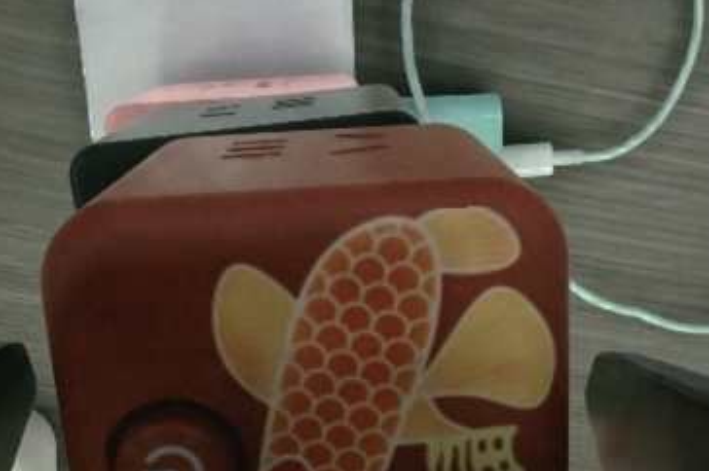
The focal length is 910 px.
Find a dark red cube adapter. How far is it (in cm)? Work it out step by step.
Pixel: (365, 423)
Edges: (54, 383), (568, 383)
Span in the image = 568 − 54 = 514 px
Actual span ≈ 5.5 cm
Distance = focal length × actual span ÷ span in the image = 910 × 5.5 ÷ 514 = 9.7 cm
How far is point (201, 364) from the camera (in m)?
0.095
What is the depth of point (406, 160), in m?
0.109
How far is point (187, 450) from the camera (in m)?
0.096
